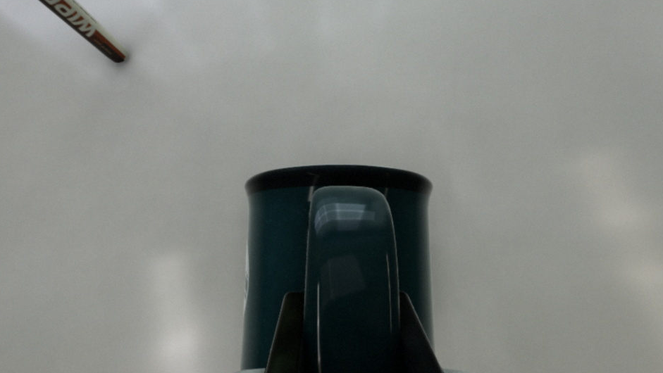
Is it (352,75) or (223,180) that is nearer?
(223,180)

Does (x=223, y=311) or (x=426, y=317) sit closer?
(x=426, y=317)

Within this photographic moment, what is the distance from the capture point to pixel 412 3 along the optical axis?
0.249 meters

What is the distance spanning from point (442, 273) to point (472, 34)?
217mm

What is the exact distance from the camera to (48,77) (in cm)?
22.6

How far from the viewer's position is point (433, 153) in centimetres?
21.6

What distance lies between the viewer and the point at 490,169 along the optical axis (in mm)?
214

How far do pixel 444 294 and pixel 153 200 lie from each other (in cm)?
23.6

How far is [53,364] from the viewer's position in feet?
0.584

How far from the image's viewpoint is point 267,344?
103 millimetres

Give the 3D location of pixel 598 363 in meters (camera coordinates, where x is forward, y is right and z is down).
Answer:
(0.184, 0.187, 0.124)

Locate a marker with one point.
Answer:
(72, 11)

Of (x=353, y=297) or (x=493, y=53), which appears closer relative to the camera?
(x=353, y=297)

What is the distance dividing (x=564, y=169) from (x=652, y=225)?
75mm

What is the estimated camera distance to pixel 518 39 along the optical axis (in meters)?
0.242

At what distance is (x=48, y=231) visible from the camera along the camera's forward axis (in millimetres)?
197

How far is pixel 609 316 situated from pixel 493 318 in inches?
3.31

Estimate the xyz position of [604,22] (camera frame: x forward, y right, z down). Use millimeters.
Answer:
(247, 256, -154)
